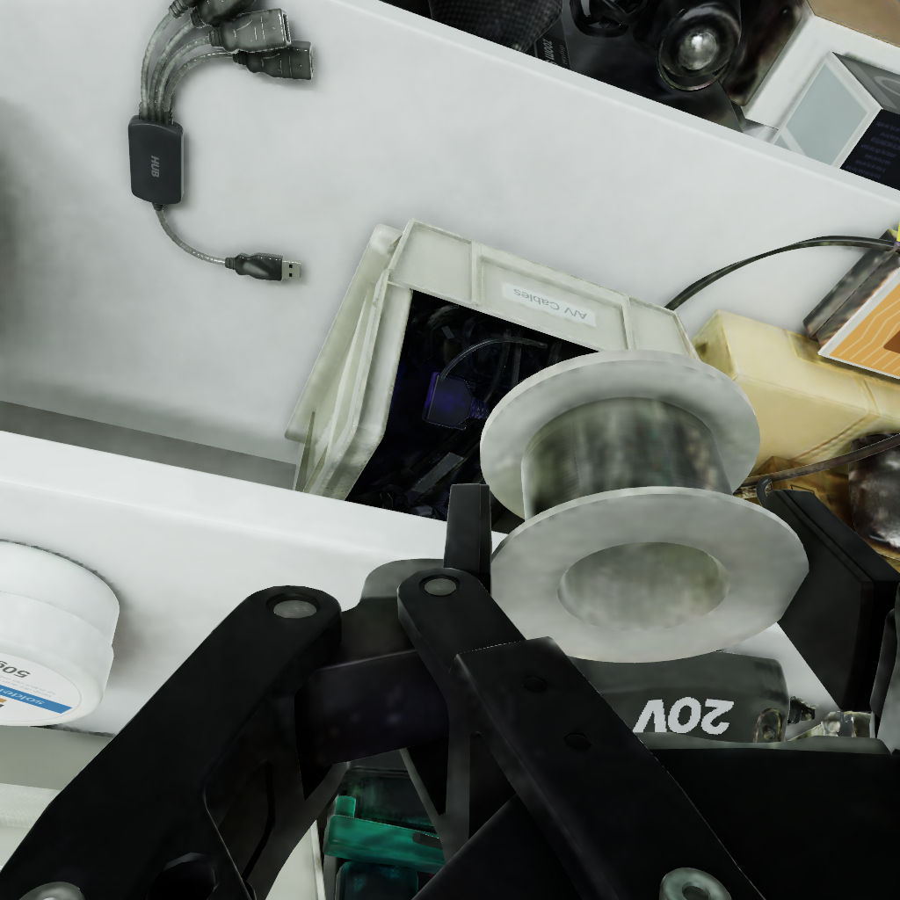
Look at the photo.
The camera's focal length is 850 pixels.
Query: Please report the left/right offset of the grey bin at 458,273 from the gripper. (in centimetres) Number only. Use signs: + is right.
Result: -3.7
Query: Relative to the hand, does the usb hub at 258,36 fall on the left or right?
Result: left
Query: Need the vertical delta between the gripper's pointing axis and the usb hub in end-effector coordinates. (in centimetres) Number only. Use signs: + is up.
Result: 12.0
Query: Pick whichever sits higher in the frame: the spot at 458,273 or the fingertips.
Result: the spot at 458,273
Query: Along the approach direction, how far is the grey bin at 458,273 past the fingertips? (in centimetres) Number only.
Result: 33.7
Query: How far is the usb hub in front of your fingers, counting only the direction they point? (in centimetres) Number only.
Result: 31.9
